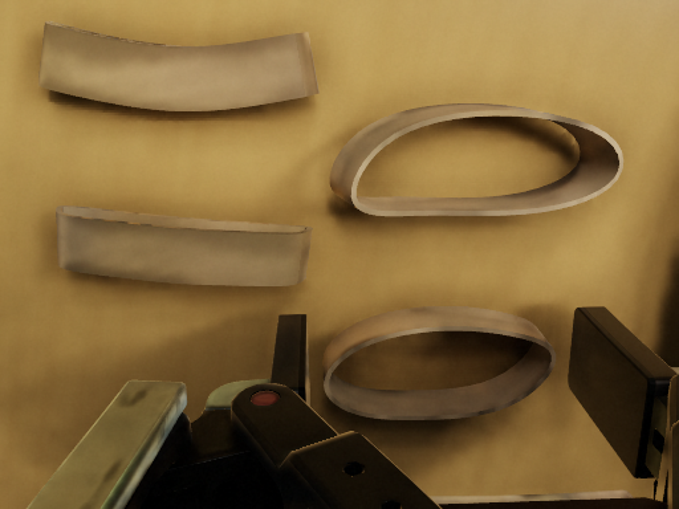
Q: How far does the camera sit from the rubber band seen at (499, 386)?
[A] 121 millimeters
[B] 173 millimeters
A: [B]
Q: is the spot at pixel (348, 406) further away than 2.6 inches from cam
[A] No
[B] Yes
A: [B]
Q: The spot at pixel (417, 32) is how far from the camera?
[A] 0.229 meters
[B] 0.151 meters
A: [B]
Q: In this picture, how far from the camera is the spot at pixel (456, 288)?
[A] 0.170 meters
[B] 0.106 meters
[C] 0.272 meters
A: [A]
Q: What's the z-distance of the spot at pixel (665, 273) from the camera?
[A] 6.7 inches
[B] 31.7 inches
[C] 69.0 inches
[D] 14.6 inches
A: [A]
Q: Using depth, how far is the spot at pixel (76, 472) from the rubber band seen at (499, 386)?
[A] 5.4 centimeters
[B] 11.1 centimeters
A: [B]
